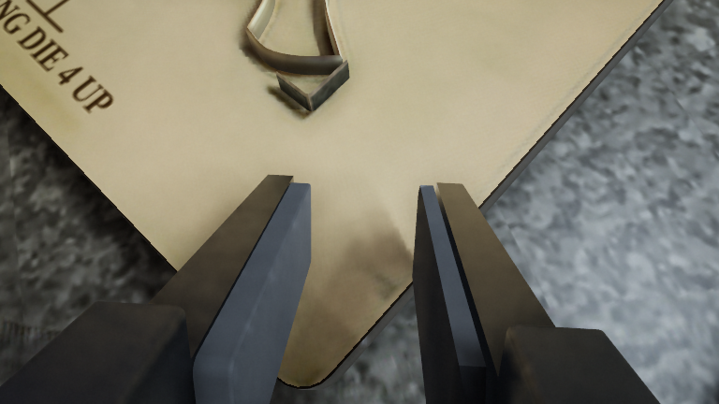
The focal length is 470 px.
Which ways, and how much each, should the gripper shift so its fingertips land on the bent metal strip in cm? Answer in JSON. Count right and down and forward as positive. Answer: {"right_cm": -1.0, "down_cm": -1.7, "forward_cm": 2.8}
Distance of pixel (38, 144) from the lens in cm? Answer in JSON. Answer: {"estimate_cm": 12.3}
Euclidean distance, fingertips → pixel (291, 135) in cm? Answer in JSON. Answer: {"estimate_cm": 3.1}
Pixel (38, 144): left or right of the hand? Answer in JSON. Answer: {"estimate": "left"}
How far past the fingertips, in the pointing direction, is pixel (359, 54) in cm? Answer in JSON. Answer: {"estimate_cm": 4.0}
how much do i slide the jaws over and up or down so they're lined up on pixel (359, 54)
Give it in cm. Answer in JSON. Count right and down as positive. Answer: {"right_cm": -0.2, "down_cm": -2.4}
